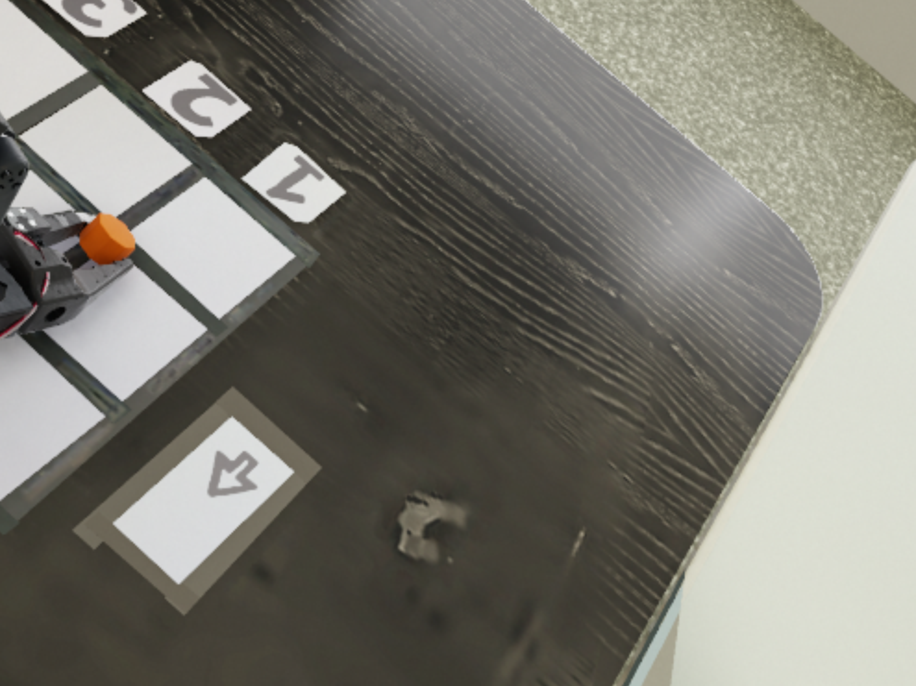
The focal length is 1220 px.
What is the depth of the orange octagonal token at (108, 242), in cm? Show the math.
Real span ≈ 3.1 cm
Endpoints: (89, 223), (124, 258)
Span in the image = √((124 − 89)² + (258 − 223)²) = 49 px
Depth = focal length × real span / span in the image = 1220 × 3.1 / 49 = 77.2 cm
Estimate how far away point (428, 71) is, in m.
1.038
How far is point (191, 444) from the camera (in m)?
0.765
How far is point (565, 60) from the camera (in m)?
1.122
